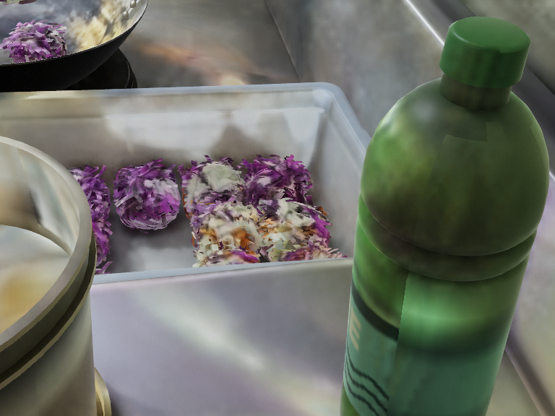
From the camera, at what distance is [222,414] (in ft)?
1.402

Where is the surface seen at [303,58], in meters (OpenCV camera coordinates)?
(0.035, -0.199, 0.987)

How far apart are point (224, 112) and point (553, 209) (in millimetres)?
424

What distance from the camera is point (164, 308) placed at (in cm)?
49.1

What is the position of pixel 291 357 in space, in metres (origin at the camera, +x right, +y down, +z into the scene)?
(0.009, 0.093, 0.464)

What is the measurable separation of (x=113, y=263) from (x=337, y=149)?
24.4cm

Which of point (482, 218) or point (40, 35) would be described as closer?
point (482, 218)

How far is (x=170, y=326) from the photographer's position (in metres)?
0.479

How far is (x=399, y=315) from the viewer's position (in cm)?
31.6

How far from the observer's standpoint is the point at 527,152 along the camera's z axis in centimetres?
27.6

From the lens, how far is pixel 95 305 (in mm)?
491

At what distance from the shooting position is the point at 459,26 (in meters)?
0.270

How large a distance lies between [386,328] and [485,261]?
0.058 m

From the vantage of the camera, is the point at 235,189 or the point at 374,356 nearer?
the point at 374,356

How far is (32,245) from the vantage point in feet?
1.284

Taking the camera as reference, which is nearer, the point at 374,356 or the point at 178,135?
the point at 374,356

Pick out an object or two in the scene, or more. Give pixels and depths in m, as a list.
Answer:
- green plastic bottle [428, 307]: 0.306 m

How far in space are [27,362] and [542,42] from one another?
1.287 feet
